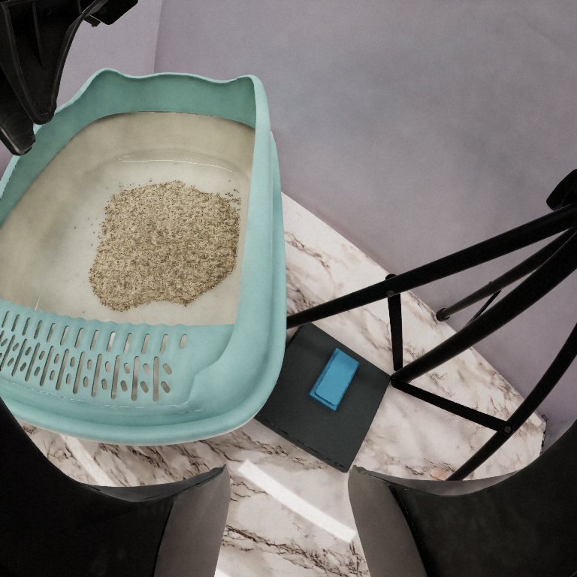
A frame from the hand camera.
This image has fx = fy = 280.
[request] How much more distant than the spot at pixel <173, 439> is the spot at pixel <67, 227> (cm)? Round it.
[reply] Roughly 16 cm.
[request] distance camera the black tripod stand near <546, 266>
(Unit: cm) Round it.
[reply] Roughly 14 cm.
[request] Work out whether the spot at pixel <380, 111> or the spot at pixel <483, 86> is the more distant one.
[reply] The spot at pixel <380, 111>.
[request] What's farther from the viewpoint: the spot at pixel <479, 419> or the spot at pixel <394, 433>?
[reply] The spot at pixel <394, 433>.
[request] Is the spot at pixel <403, 32> less than 9 cm out from the lens? True or false?
[reply] False.
